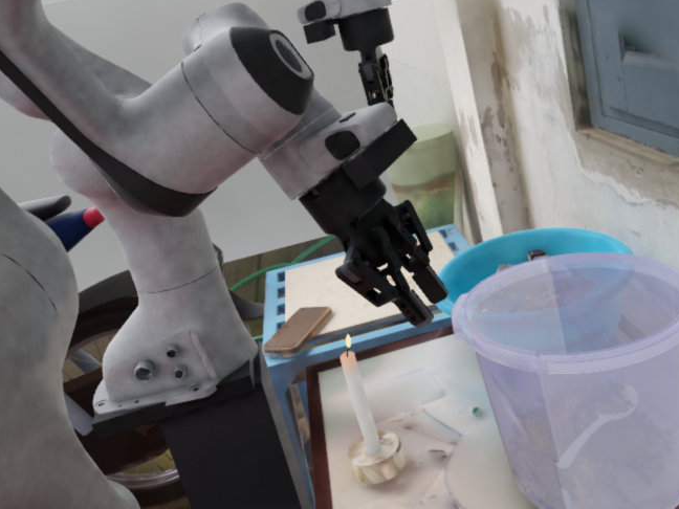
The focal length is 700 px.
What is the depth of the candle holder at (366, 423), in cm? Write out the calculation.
Physical span ~ 13.9 cm
Edges: (346, 351), (383, 481)
Span in pixels = sqrt((383 - 346)**2 + (481 - 351)**2) = 135 px
Depth = focal length * physical span / span in pixels = 700 * 13.9 / 135 = 72.1 cm
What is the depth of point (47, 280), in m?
0.332
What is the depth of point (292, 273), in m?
1.643
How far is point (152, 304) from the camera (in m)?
0.905
